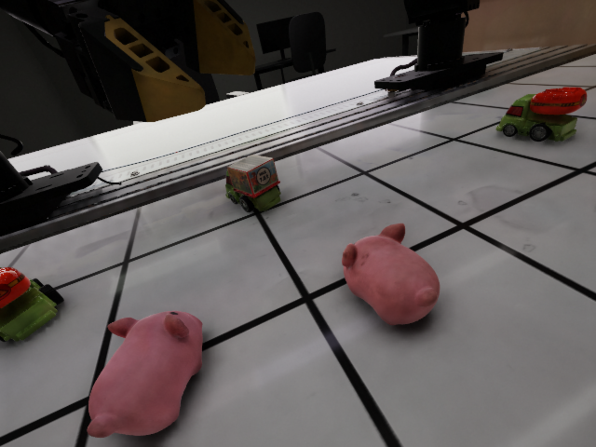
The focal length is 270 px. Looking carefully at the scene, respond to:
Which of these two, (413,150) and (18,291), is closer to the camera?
(18,291)

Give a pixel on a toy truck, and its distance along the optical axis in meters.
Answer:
[256, 173], 0.197 meters

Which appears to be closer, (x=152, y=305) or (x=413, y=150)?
(x=152, y=305)

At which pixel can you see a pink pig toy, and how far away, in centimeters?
[150, 386], 8.9 centimeters

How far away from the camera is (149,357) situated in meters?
0.095

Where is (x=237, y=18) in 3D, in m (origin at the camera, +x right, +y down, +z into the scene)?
(-0.049, -0.166, 0.219)

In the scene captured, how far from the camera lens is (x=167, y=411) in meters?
0.092

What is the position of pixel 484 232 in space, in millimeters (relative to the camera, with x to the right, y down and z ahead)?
(102, 5, 148)

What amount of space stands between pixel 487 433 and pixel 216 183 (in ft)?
0.880

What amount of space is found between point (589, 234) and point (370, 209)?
0.109 meters

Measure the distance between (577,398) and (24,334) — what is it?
243 millimetres

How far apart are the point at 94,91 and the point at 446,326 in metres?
0.257

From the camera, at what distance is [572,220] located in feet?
0.470

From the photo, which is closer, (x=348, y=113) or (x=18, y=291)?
(x=18, y=291)

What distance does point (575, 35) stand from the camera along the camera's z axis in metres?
0.506

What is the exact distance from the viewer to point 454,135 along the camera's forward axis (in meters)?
0.266

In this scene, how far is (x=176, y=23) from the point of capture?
0.225 metres

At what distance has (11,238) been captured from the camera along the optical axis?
10.98 inches

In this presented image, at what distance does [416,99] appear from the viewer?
411mm
